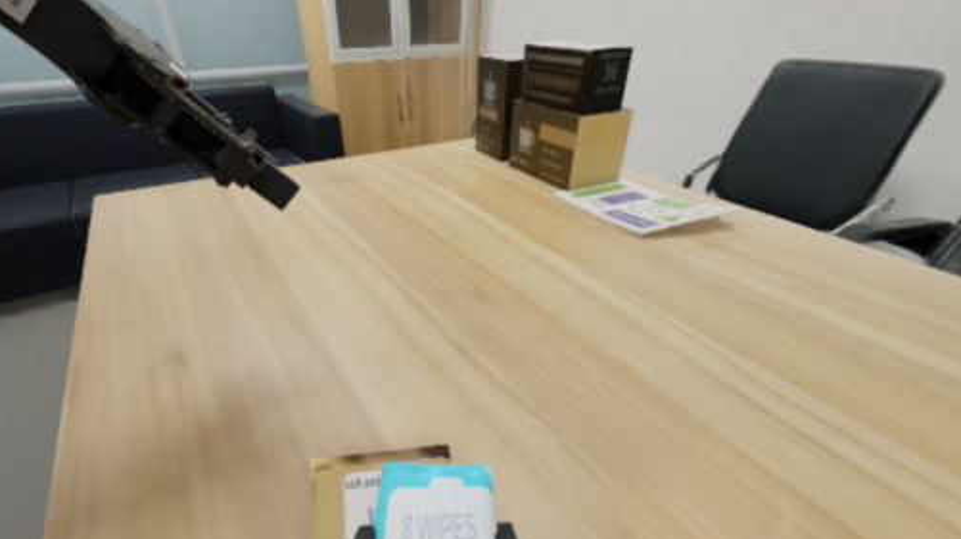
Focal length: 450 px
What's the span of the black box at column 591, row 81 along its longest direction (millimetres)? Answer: 143 millimeters.
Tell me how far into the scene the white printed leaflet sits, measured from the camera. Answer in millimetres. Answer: Roughly 585 millimeters from the viewpoint.
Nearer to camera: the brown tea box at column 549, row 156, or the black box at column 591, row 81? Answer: Pretty sure it's the black box.
